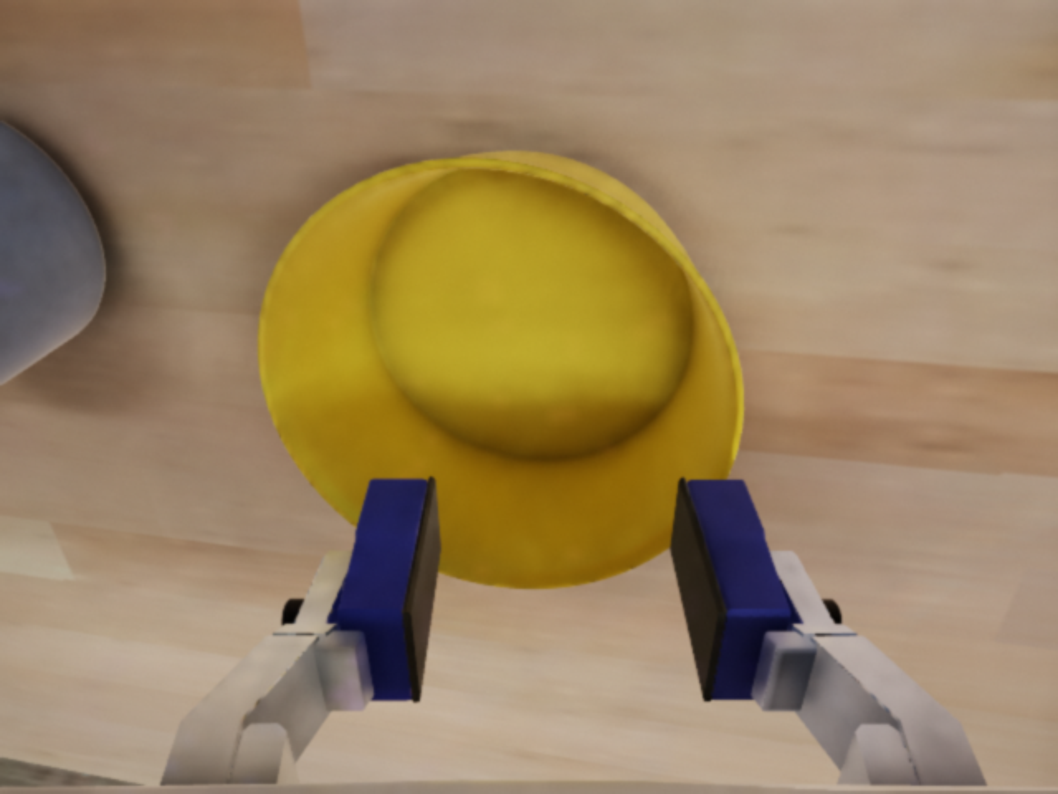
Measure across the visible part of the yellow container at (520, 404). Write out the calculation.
Real size ≈ 11.9 cm
Edge pixels: (374, 175), (626, 570)
Size in pixels = sqrt((626 - 374)^2 + (570 - 175)^2) = 469 px
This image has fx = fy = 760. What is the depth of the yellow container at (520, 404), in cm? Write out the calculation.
Distance from the camera = focal length * real size / size in pixels = 760 * 11.9 / 469 = 19.3 cm
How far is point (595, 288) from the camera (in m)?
0.213
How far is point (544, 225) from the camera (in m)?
0.206
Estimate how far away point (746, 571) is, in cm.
11.8
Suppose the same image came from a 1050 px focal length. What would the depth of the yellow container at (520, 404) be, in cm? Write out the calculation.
Distance from the camera = focal length * real size / size in pixels = 1050 * 11.9 / 469 = 26.6 cm
